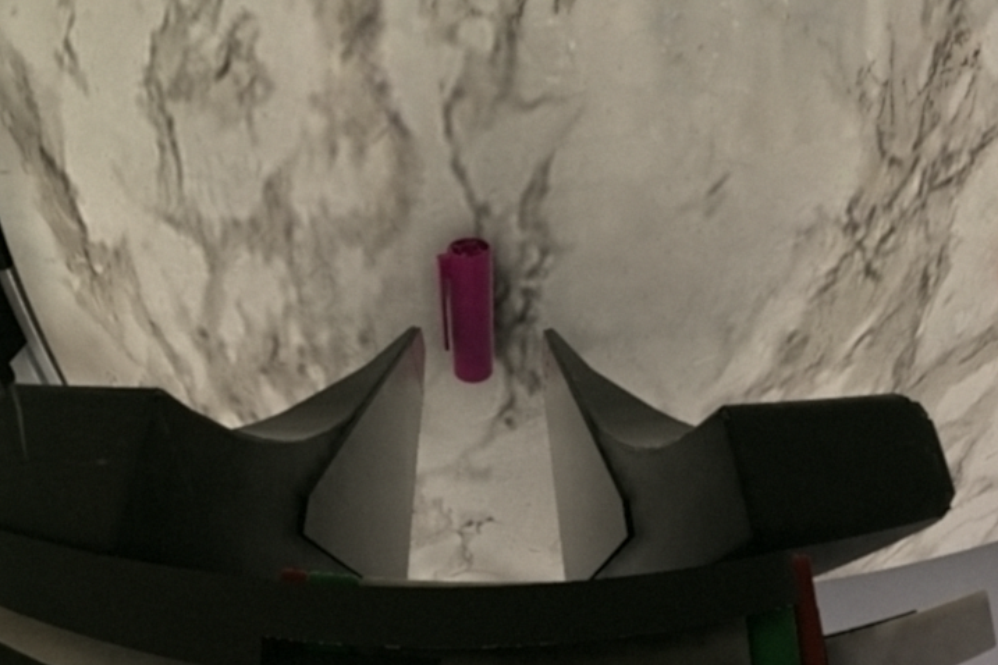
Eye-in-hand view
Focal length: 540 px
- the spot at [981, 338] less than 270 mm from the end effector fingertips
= yes
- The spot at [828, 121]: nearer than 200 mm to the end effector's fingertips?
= yes
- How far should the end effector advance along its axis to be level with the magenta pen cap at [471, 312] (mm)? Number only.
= 7
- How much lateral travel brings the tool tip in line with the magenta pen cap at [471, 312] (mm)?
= left by 6
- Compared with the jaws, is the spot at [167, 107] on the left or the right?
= left
